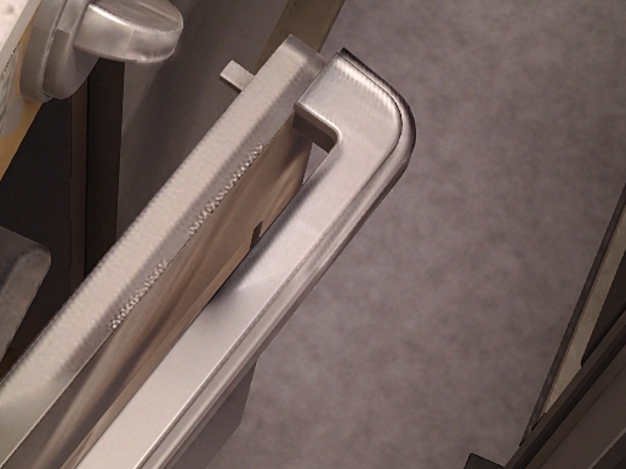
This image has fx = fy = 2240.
Estimate how far from the lens the oven knob at (102, 11) is. Answer in a sentence. Answer: I'd say 22.6 in.
distance from the oven door at (100, 412) to the oven knob at (102, 11)? Tell me briefly. Answer: roughly 5.6 in
the oven door at (100, 412) or the spot at pixel (166, 152) nearer to camera
Answer in a sentence. Answer: That's the oven door at (100, 412).
Tell me the distance from the viewpoint to the spot at pixel (440, 432). Tell me briefly. Answer: Roughly 42.5 in from the viewpoint.
Distance of the spot at pixel (178, 228) relative to the spot at pixel (426, 343)? Tell me briefly. Answer: About 19.2 in apart.
How far into the scene is the spot at pixel (375, 257), counting from the camera? Answer in a sentence. Answer: I'd estimate 43.6 in.
Which object, the spot at pixel (178, 228) or the spot at pixel (426, 343), has more distance to the camera? Answer in a sentence. Answer: The more distant is the spot at pixel (426, 343).
Is the spot at pixel (403, 1) out past 60 in from the camera? Answer: no
